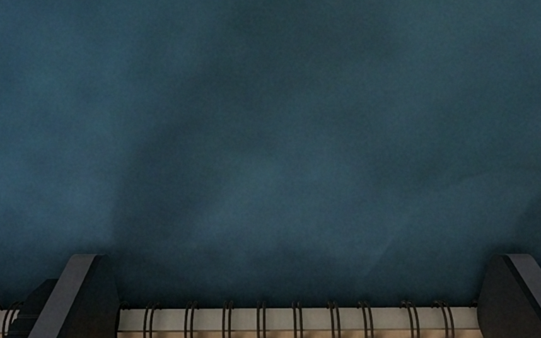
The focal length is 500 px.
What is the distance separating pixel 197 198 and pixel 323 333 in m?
0.044

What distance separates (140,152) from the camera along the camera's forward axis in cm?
10.5

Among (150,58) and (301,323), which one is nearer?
(150,58)

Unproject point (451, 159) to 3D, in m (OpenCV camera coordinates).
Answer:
(0.038, -0.002, 0.106)

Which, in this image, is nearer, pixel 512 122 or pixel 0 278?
pixel 512 122

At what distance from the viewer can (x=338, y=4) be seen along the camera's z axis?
9.0 centimetres

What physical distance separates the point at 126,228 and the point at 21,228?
0.024 metres

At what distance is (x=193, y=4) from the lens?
90 mm

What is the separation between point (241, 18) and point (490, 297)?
8.1 centimetres

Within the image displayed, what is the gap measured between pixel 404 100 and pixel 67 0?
0.065 meters

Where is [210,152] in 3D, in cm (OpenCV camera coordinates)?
(-1.3, -0.3, 10.5)

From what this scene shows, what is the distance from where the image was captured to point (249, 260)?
120 millimetres

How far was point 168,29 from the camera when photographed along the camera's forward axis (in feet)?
0.303

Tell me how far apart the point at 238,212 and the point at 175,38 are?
0.133 ft

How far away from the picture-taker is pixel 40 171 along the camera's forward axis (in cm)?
10.7

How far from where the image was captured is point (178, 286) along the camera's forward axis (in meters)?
0.124

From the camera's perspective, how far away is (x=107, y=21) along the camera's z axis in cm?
9.2

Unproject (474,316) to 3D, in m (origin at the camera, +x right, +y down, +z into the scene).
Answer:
(0.050, 0.036, 0.123)

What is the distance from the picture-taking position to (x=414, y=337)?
11.9 cm
